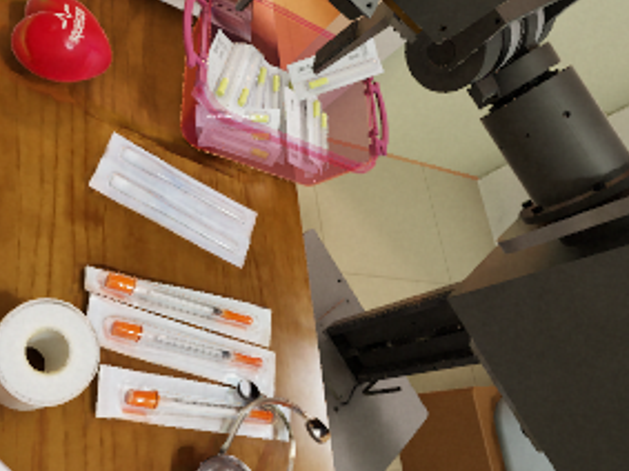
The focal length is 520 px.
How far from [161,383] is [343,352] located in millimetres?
869

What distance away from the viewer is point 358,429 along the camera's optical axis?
1.212m

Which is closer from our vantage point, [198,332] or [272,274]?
[198,332]

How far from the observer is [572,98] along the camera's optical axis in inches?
22.68

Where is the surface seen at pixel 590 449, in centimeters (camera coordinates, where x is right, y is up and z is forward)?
(28.5, -23.4, 64.6)

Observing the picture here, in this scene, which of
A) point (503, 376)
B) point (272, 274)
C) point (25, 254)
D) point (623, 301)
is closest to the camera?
point (25, 254)

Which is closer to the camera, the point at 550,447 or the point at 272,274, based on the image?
the point at 272,274

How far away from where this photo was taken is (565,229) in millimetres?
573

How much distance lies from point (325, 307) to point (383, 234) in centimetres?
81.3

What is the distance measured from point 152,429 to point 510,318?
17.10 inches

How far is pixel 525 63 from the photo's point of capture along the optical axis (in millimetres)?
576

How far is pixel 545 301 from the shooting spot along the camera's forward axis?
1.983ft

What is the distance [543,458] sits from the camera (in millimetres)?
1421

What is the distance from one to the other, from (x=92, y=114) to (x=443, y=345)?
848mm

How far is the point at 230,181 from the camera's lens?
459 mm

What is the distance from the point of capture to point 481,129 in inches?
86.77

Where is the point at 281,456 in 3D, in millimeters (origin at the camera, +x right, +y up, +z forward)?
(-29, -167, 396)
